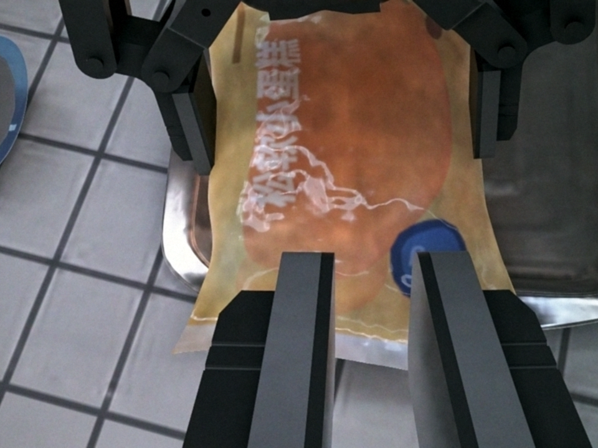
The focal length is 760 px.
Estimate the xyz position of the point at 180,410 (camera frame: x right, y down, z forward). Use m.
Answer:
(-0.042, 0.066, 0.272)

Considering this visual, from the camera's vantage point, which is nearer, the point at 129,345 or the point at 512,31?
the point at 512,31

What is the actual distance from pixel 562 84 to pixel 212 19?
16.1 centimetres

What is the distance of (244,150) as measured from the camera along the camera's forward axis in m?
0.25

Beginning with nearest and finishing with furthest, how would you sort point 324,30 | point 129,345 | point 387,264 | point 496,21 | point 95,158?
point 496,21, point 387,264, point 324,30, point 129,345, point 95,158

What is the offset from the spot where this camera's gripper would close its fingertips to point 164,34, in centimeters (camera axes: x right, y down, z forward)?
(-4.8, -6.9, 11.9)

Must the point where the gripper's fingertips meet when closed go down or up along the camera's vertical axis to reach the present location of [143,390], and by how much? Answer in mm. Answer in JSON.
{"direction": "down", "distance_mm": 44}

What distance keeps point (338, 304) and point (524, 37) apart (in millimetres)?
97

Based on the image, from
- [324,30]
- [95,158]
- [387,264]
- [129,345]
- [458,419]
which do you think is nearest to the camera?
[458,419]

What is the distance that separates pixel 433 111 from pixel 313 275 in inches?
6.48

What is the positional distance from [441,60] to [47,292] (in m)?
0.17

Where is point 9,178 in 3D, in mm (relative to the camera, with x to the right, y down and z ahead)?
(-115, -18, 310)

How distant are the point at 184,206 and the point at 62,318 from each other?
0.203 ft

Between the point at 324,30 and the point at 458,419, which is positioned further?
the point at 324,30

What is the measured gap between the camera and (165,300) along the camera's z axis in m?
0.29

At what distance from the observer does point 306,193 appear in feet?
0.78

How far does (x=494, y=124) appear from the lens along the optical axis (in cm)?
23.5

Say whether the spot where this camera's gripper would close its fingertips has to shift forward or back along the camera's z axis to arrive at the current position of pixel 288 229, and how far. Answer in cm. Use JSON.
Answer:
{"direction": "forward", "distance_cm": 13.9}

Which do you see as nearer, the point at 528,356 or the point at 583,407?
the point at 528,356

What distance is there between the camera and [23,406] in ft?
0.91

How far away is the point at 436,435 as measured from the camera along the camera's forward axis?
0.08 m

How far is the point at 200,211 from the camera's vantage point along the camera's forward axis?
0.928ft

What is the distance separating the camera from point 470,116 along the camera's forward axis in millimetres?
252

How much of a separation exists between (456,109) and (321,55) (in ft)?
0.16

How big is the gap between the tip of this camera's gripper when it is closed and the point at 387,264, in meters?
0.14

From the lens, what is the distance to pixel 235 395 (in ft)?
0.26

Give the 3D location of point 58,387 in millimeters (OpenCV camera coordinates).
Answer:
(-86, 59, 278)
